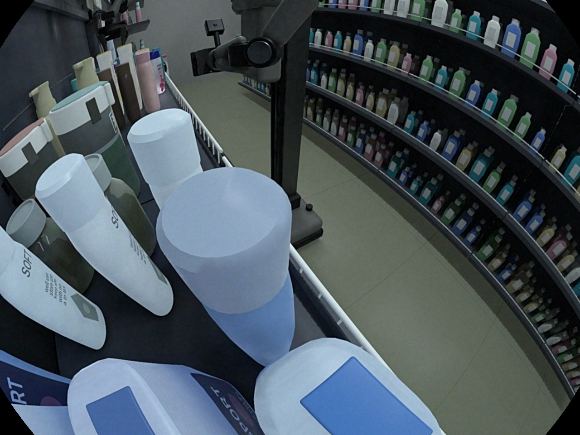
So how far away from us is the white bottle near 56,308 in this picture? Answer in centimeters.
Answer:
10.9 cm
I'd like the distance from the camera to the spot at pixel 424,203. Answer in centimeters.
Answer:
142.7 cm
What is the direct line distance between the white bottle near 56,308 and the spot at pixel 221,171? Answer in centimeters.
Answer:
19.7 cm
